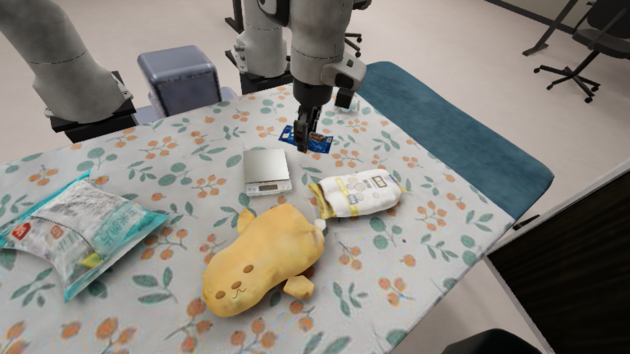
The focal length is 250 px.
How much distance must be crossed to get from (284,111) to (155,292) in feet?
1.736

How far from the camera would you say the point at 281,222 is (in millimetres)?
432

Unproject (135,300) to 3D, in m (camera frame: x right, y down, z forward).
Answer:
(-0.283, 0.195, 0.397)

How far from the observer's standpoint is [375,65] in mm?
979

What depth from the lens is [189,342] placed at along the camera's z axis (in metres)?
0.371

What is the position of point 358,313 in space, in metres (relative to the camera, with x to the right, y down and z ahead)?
(0.074, 0.229, 0.421)

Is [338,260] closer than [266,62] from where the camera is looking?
Yes

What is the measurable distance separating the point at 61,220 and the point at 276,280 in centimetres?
37.0

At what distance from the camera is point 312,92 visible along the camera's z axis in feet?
1.434

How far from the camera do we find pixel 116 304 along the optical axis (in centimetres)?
39.0

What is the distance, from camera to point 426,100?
865 mm

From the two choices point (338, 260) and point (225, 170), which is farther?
point (225, 170)

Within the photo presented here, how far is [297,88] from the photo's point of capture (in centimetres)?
44.7

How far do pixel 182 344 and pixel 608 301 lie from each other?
3.619ft

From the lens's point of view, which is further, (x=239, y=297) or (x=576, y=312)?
(x=576, y=312)

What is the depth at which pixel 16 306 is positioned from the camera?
1.230ft

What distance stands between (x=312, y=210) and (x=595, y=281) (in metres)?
0.892

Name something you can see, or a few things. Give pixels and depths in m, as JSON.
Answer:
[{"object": "blue cookie packet", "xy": [325, 142], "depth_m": 0.566}, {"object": "yellow-orange plush toy", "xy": [250, 275], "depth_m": 0.379}, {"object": "kitchen scale", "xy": [269, 179], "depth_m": 0.554}]
